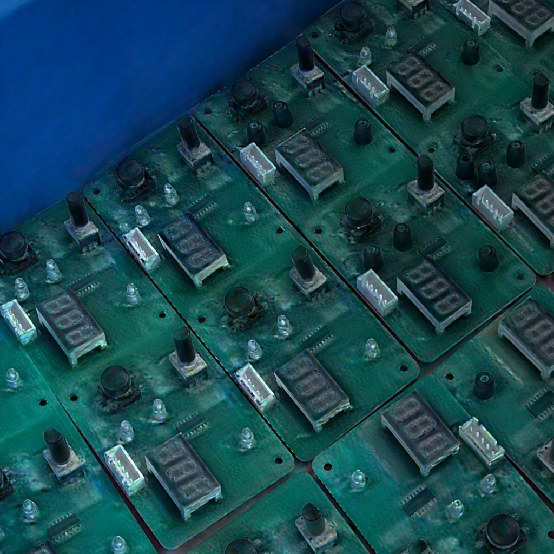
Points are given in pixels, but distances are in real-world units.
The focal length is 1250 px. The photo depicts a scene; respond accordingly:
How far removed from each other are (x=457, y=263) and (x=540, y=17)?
105 millimetres

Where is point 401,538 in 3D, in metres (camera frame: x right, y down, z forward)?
(0.039, 0.081, 0.390)

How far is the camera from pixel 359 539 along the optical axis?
0.395 m

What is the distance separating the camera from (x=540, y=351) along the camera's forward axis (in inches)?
15.82

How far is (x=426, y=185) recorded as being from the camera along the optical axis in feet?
1.426

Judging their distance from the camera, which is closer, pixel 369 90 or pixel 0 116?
pixel 0 116

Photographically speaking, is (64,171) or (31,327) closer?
(31,327)

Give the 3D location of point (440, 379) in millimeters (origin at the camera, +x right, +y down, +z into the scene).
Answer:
(54, 34, 413)

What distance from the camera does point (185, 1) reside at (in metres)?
0.439

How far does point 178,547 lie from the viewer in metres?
0.399

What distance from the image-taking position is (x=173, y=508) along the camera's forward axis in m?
0.397

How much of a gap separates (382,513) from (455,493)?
24 mm

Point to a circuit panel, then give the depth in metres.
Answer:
[77,344], 0.421 metres

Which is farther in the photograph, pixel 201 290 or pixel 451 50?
pixel 451 50

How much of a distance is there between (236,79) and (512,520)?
0.204 m

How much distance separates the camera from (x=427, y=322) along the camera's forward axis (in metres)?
0.425

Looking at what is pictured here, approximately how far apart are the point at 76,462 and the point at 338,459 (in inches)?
3.30

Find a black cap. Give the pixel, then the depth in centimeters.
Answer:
[466,162], 44.3 centimeters

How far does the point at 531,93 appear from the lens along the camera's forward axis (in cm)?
46.4
